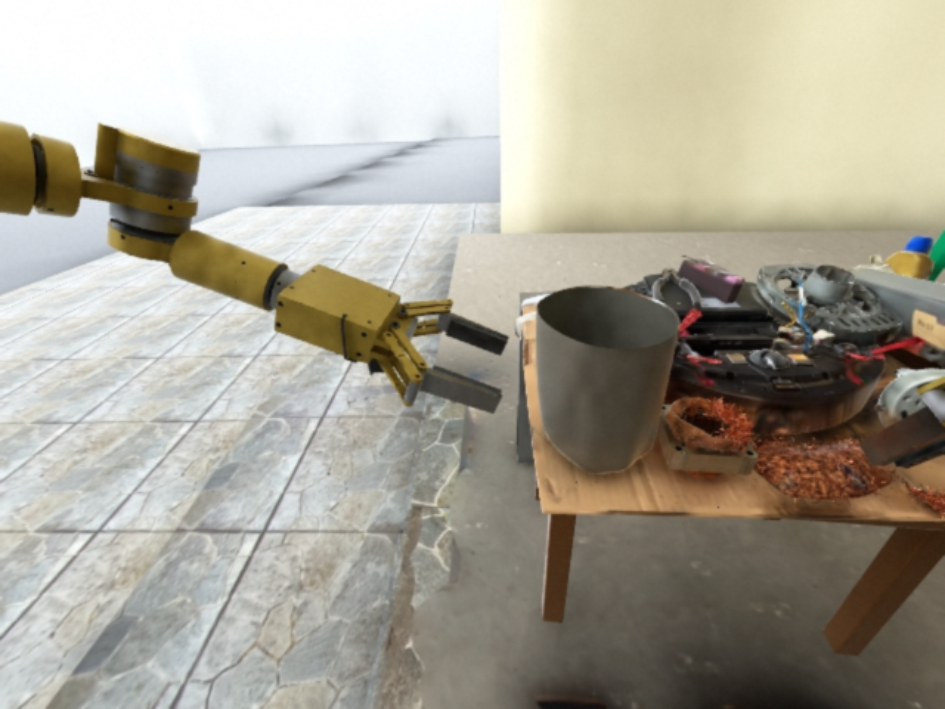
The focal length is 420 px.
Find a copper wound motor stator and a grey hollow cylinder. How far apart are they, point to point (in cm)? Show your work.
Copper wound motor stator: at (702, 449), depth ≈ 40.6 cm
Grey hollow cylinder: at (592, 380), depth ≈ 35.9 cm
Offset in the image plane ≈ 13.6 cm
Depth offset = 40.6 - 35.9 = 4.7 cm
Distance = √(offset in the image plane² + depth offset²) = √(13.6² + 4.7²) = 14.4 cm
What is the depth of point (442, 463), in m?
1.06
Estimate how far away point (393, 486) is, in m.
1.11
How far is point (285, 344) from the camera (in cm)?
180.1
